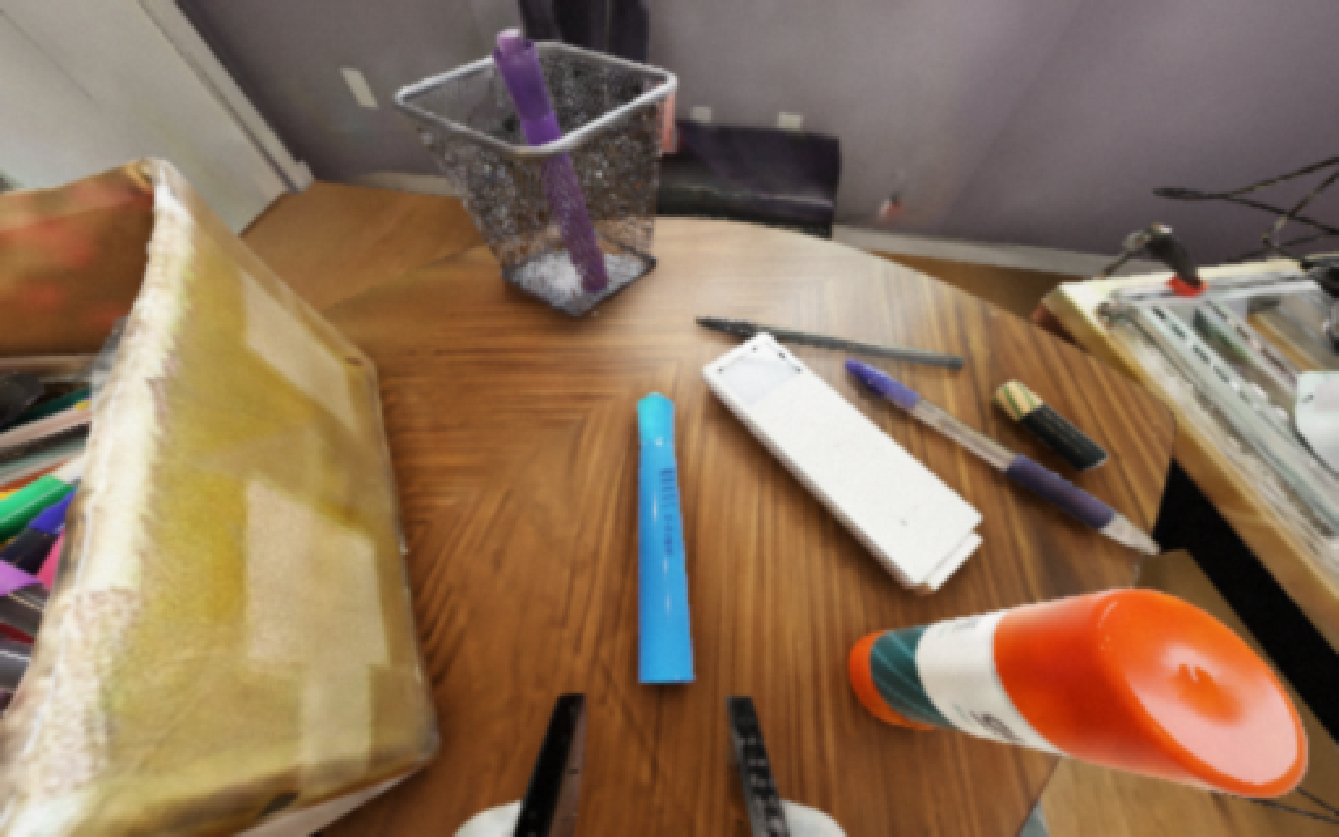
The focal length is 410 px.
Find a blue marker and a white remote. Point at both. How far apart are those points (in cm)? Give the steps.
Blue marker: at (657, 615), depth ≈ 14.4 cm
White remote: at (754, 383), depth ≈ 20.2 cm
Difference across the image ≈ 9.9 cm
Depth difference = 20.2 − 14.4 = 5.8 cm
Total distance = √(difference across the image² + depth difference²) = √(9.9² + 5.8²) = 11.5 cm
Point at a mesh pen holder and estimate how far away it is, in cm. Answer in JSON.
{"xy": [529, 275], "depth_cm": 26.4}
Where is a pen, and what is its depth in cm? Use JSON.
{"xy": [1031, 472], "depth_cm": 18.0}
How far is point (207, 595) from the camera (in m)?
0.084
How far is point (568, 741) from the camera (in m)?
0.092
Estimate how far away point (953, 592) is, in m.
0.164
